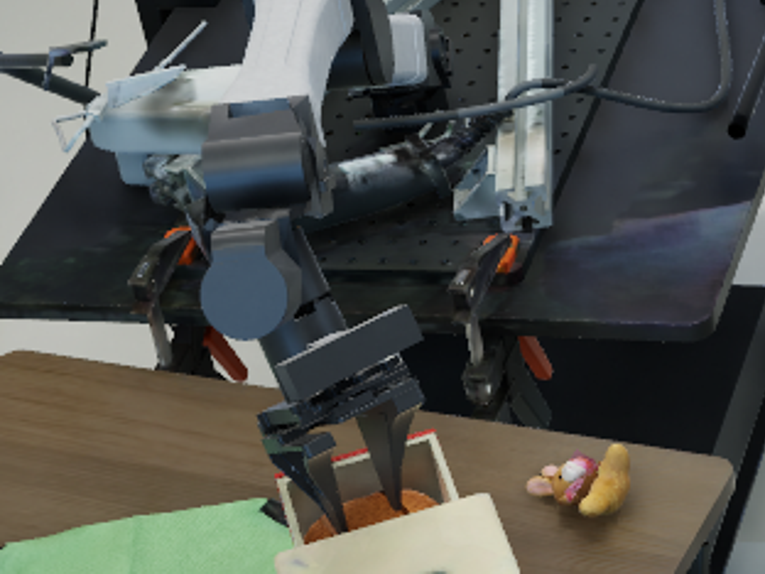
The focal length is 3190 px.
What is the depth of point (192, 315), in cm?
248.5
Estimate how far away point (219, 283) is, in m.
2.013
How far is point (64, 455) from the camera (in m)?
2.401
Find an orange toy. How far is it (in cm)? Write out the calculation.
Pixel: (609, 484)
Endpoints: (575, 451), (584, 514)
Apparent size = √((584 − 575)² + (514 − 451)²) = 64 px
Actual size ≈ 4.4 cm
Distance = focal length × actual size / apparent size = 3190 × 4.4 / 64 = 219.3 cm
